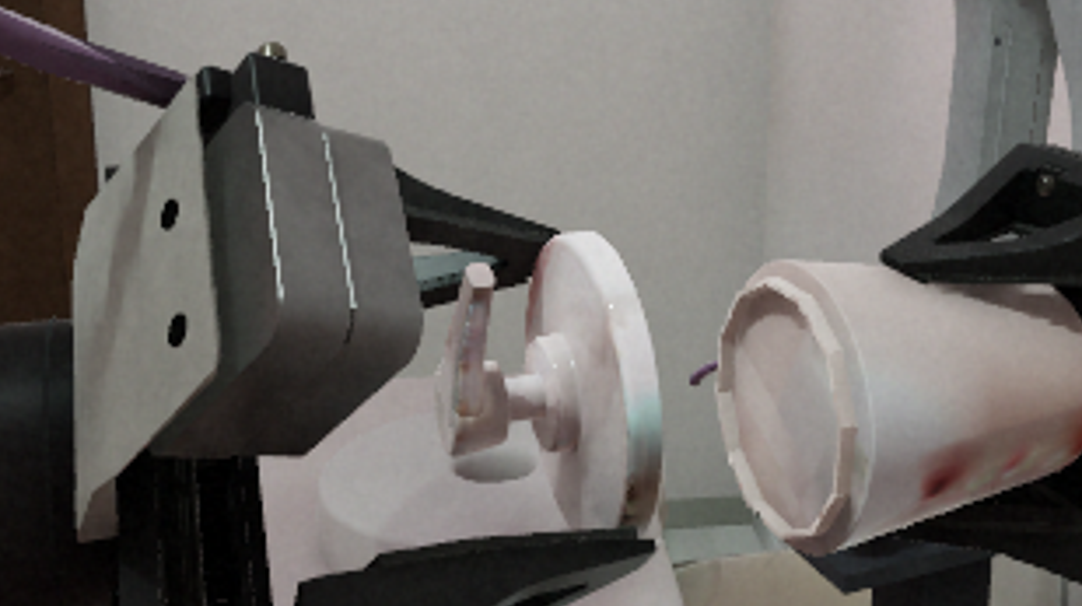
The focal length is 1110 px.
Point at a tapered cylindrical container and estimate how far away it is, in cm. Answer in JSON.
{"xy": [985, 401], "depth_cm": 27.8}
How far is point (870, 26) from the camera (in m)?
1.712
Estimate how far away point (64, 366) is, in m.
0.199
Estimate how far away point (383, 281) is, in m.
0.160
